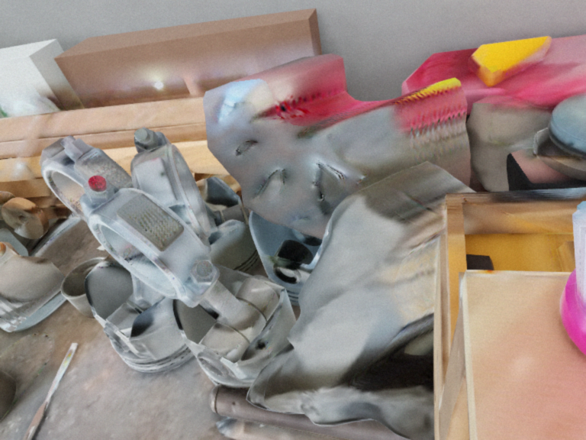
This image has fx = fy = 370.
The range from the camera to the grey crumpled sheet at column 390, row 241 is 0.25 m.
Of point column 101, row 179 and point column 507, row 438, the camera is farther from point column 101, row 179.
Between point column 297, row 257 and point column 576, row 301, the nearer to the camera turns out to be point column 576, row 301.
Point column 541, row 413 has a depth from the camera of 0.09 m.
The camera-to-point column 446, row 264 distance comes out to 0.25 m.
